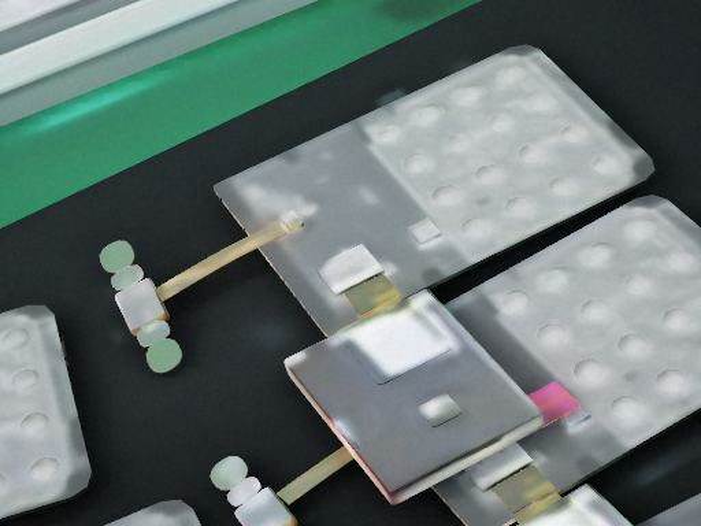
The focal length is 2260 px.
Query: Could you figure out which of pixel (373, 436) and pixel (147, 67) is farther away? Answer in a sentence.
Result: I think pixel (147, 67).
Query: Tell me the distance from the viewpoint to the circuit board at (479, 184). Tell me briefly.
Result: Depth: 50.1 cm.
Query: Which object has the greater depth, pixel (405, 148) or pixel (128, 73)? Answer in a sentence.
Result: Pixel (128, 73) is deeper.
Query: I want to know how far pixel (23, 222) is from the camera. Tell me briefly.
Result: Maybe 52.0 cm.
Query: i need the depth for pixel (69, 482)
Tell me briefly.
Result: 45.8 cm or so.
